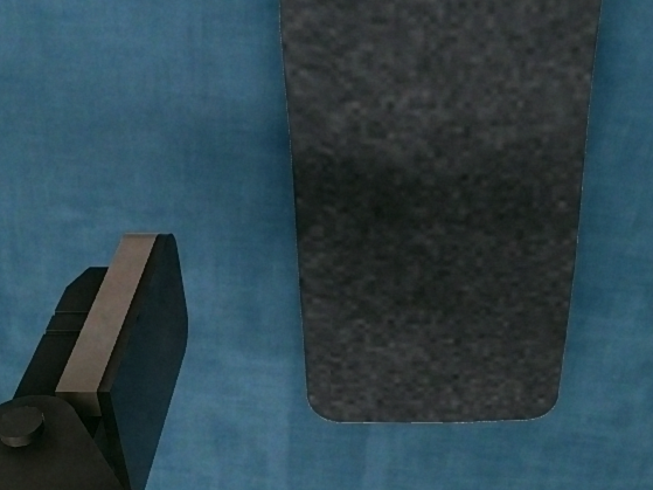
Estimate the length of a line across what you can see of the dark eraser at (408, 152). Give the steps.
Real size ~ 5.3 cm
Endpoints: (290, 152), (584, 152)
Size in the image = 584 - 290 = 294 px
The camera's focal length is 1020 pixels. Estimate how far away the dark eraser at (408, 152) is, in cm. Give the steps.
Depth = focal length * real size / size in the image = 1020 * 5.3 / 294 = 18.4 cm
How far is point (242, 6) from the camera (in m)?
0.193
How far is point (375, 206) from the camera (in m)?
0.189
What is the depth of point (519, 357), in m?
0.208
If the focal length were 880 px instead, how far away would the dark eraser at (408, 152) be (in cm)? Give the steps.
Depth = focal length * real size / size in the image = 880 * 5.3 / 294 = 15.9 cm
